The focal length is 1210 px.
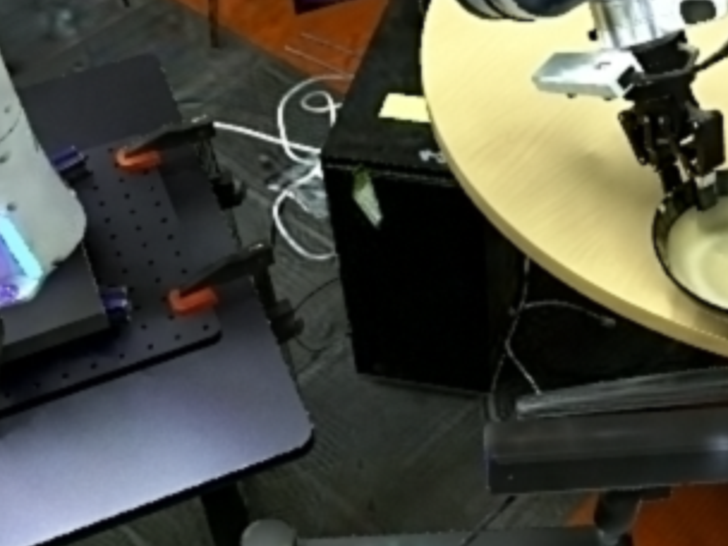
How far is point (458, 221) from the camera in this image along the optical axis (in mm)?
1728

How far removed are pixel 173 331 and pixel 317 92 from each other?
1559mm

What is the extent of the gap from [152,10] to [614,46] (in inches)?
76.05

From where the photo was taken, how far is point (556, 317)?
2.117m

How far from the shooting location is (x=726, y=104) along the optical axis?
1.364 meters

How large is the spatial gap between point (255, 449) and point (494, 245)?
88.5 centimetres

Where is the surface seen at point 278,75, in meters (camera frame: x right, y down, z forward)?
(-0.182, -0.429, 2.662)

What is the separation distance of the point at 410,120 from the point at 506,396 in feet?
1.739

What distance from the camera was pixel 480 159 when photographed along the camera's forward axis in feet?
4.394

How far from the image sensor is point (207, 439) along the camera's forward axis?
1038mm

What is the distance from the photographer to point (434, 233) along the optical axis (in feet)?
5.776

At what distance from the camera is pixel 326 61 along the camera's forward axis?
2.682m

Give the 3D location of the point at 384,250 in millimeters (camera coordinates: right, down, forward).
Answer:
(32, -34, 1818)

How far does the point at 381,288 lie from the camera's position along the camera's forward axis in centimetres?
188.5

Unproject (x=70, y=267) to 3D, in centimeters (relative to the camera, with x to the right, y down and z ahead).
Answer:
(-26.2, -0.5, 111.8)

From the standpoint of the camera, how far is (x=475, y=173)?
1.324m
